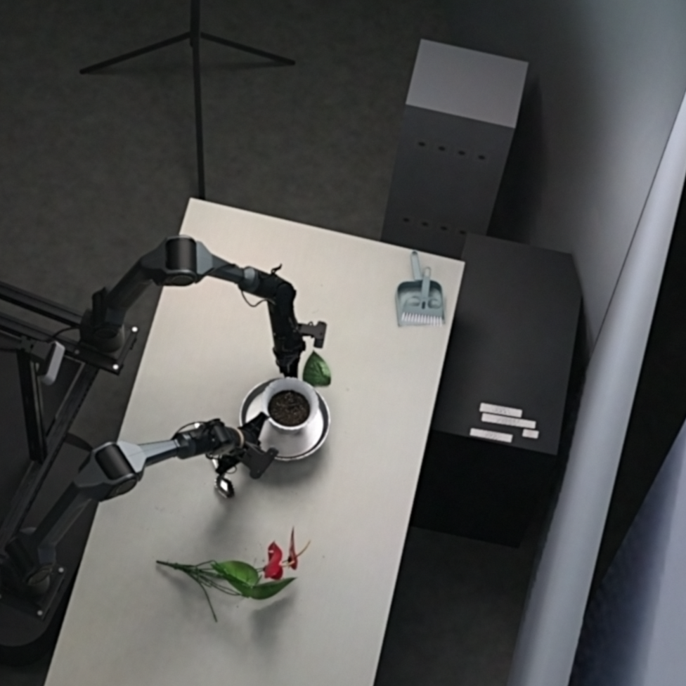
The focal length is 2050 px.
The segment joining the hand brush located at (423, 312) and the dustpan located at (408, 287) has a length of 0.08 m.
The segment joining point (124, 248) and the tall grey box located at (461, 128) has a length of 1.10 m.
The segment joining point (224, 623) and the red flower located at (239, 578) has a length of 0.11 m.
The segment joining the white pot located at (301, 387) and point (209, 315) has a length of 0.34 m.
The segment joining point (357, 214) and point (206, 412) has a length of 1.31 m.
